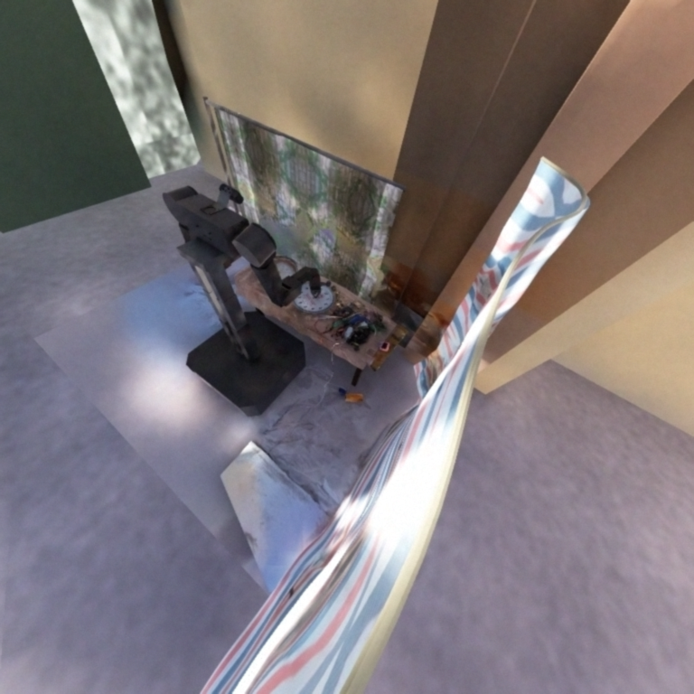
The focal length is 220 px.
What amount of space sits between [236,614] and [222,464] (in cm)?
67.7

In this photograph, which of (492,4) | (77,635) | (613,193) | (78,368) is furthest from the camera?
(78,368)

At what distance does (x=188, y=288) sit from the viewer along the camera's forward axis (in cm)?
208.6

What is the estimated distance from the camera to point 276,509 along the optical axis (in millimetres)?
1276

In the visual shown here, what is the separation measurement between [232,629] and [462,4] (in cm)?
259.6

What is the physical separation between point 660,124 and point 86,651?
2.88 metres

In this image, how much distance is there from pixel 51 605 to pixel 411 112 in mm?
2709

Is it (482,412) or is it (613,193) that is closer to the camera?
(613,193)

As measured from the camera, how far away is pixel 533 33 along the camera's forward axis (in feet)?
2.26

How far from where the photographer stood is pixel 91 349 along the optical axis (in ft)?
5.44

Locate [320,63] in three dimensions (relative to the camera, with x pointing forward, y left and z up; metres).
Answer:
(1.719, 0.208, 2.210)

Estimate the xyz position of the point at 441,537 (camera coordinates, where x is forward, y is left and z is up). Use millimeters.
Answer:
(1311, -562, -1132)

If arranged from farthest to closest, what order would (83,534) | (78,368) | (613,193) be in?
(78,368), (83,534), (613,193)

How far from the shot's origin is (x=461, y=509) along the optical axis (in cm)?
140.1

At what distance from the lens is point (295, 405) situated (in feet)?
5.32

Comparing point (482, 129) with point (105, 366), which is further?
point (105, 366)

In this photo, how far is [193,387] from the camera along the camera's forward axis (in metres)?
1.60

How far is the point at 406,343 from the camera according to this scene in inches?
77.73

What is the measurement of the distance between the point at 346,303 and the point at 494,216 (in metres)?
0.94

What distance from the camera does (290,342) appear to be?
1.63 meters

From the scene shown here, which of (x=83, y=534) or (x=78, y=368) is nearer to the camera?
(x=83, y=534)

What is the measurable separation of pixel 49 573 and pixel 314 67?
3.57m

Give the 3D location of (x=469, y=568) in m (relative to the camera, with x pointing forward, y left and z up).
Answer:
(1.250, -0.695, -1.258)
